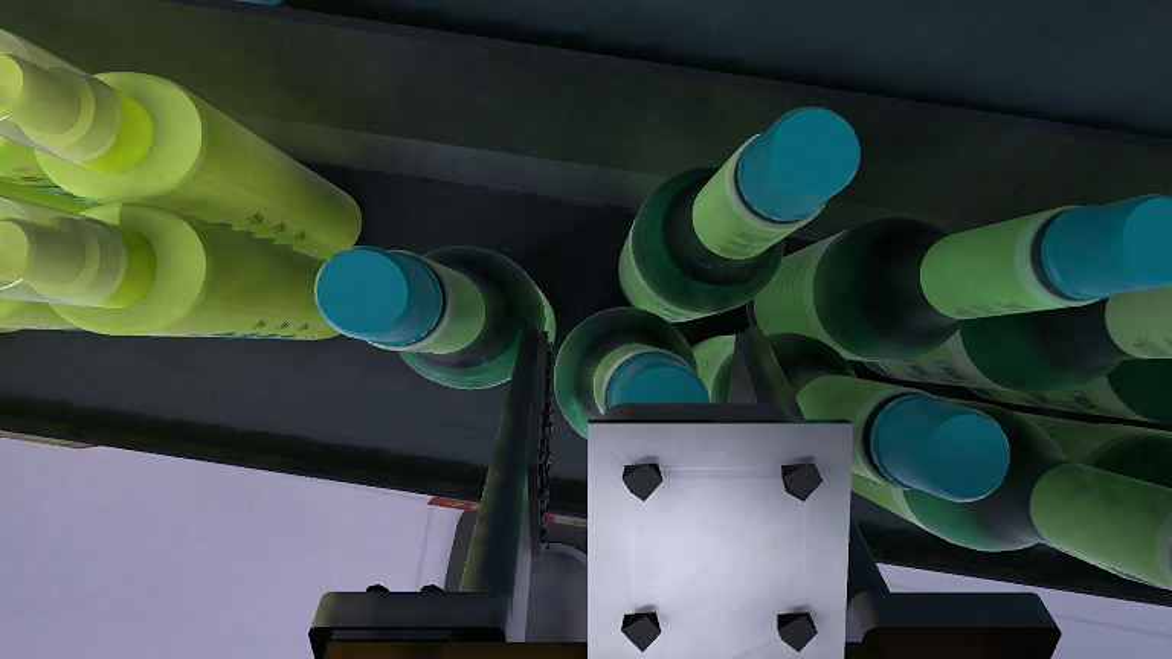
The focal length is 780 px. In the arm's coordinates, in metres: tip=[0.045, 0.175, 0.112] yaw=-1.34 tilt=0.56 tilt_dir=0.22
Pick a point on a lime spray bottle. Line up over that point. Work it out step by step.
Lime spray bottle: pixel (261, 286)
Going straight down, the gripper lands at: (612, 359)
Error right in the image ≈ -0.121 m
Error up in the image ≈ 0.027 m
Image right, in the arm's axes = (cos(yaw), sin(yaw)) = (cos(-1.34), sin(-1.34)) = (0.229, -0.973)
Image up, in the arm's axes = (-sin(yaw), cos(yaw)) = (0.973, 0.229)
Move = error right × image right + error up × image up = -0.121 × (0.229, -0.973) + 0.027 × (0.973, 0.229) = (-0.001, 0.124) m
New position = tip + move = (0.045, 0.175) + (-0.001, 0.124) = (0.044, 0.299) m
Length of the move = √((-0.001)² + 0.124²) = 0.124 m
Lined up before moving (within 0.02 m)? 0.124 ≥ 0.02, so no
